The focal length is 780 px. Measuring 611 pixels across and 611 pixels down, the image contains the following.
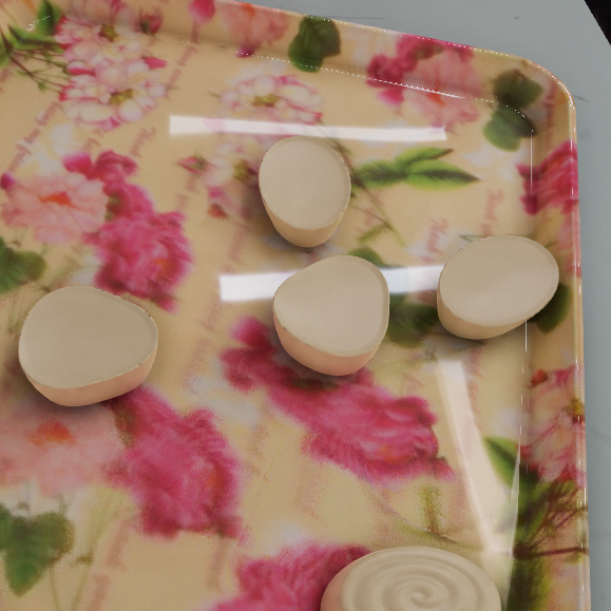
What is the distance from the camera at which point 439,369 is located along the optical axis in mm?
220

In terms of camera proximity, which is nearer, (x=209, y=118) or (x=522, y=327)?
(x=522, y=327)

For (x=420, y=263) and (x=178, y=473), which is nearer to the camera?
(x=178, y=473)

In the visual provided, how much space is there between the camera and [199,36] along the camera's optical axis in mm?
298

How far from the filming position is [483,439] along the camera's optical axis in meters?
0.21

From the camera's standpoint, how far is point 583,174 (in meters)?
0.28

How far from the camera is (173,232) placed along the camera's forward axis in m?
0.24

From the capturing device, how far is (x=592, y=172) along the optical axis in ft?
0.93

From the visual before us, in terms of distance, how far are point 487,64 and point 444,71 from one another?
1.5 centimetres

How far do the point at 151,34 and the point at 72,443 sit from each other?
173 millimetres

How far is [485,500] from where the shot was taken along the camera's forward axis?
198 millimetres

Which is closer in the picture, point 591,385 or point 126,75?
point 591,385

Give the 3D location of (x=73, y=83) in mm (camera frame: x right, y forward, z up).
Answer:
(-83, 278, 79)

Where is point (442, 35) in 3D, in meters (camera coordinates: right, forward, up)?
(0.057, 0.325, 0.113)

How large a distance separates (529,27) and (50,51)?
7.77 inches

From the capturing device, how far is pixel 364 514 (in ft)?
0.63

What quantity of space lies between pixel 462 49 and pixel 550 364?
0.435 feet
